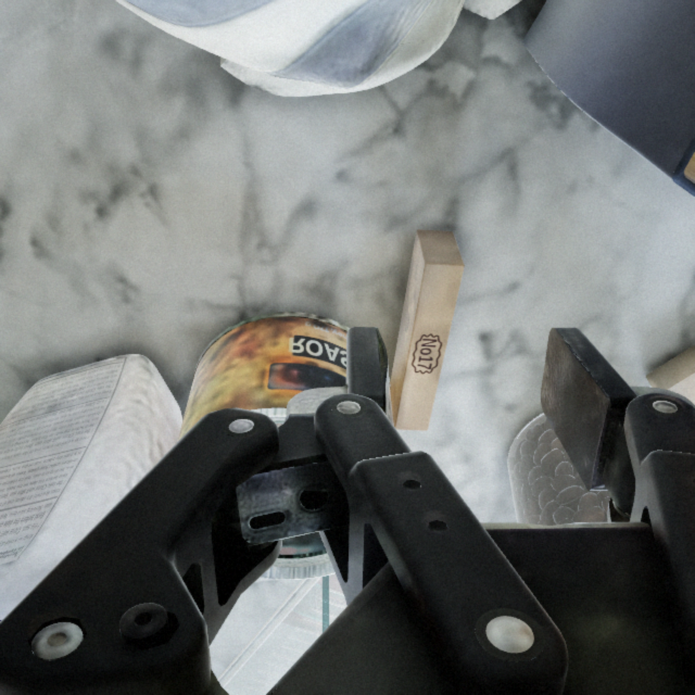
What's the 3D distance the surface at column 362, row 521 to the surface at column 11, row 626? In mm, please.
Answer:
Estimated: 45 millimeters.
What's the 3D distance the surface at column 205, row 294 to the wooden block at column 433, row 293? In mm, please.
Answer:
Estimated: 90 millimeters.
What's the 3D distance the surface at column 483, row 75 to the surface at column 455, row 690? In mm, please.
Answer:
Estimated: 203 millimeters.
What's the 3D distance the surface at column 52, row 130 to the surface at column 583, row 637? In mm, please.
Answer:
Estimated: 228 millimeters.
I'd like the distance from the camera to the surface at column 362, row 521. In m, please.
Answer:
I'd say 0.100 meters.
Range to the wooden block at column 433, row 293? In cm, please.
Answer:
The wooden block at column 433, row 293 sits about 24.5 centimeters away.
